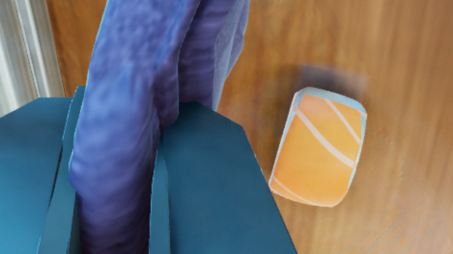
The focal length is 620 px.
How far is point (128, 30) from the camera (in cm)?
7.7
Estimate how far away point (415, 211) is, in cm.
26.1
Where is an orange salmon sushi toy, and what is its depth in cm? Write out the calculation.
Position in the image: (296, 176)
Edge pixels: (282, 137), (358, 159)
Apparent span = √((358 - 282)² + (159 - 137)²) = 79 px
True span ≈ 2.8 cm
Depth = focal length · true span / apparent span = 620 · 2.8 / 79 = 22.0 cm
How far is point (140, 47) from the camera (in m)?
0.077
